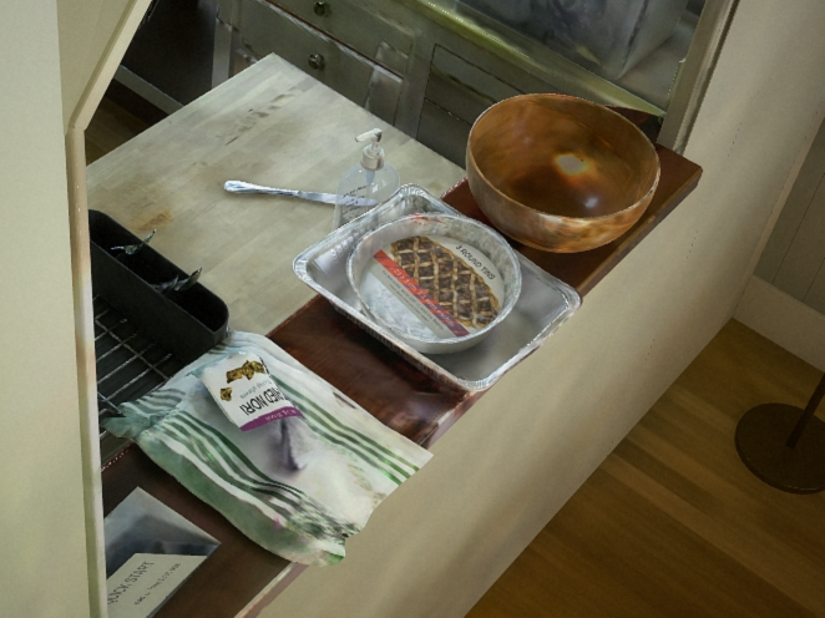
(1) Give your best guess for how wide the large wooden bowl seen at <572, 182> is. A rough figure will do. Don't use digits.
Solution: twenty-eight centimetres
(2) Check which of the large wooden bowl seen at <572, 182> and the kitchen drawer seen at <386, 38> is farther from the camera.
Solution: the kitchen drawer
